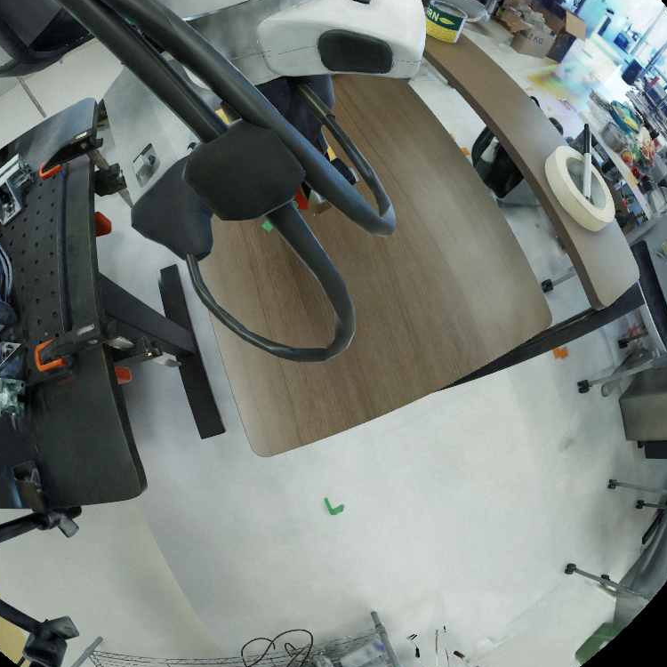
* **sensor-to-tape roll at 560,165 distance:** 28 cm
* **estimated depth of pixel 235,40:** 8 cm
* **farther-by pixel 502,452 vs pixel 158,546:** 24 cm
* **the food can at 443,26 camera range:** 32 cm
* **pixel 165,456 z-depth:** 93 cm
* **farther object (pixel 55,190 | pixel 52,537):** pixel 52,537
